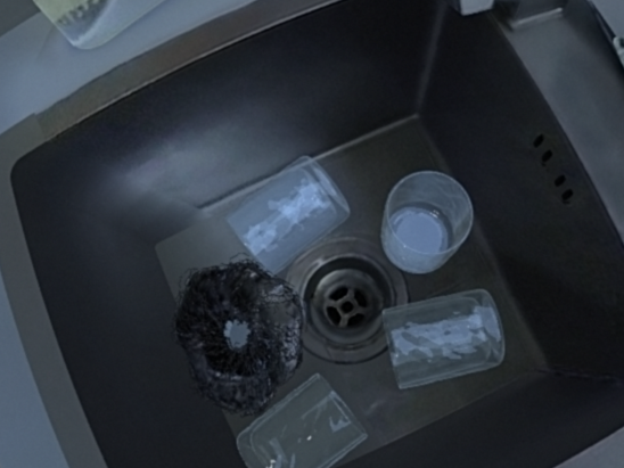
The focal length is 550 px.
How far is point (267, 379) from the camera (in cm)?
36.5
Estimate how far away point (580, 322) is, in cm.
37.5
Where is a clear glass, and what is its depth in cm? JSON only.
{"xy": [310, 450], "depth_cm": 41.6}
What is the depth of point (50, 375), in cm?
27.5
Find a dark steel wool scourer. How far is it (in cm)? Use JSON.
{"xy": [268, 339], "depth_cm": 36.8}
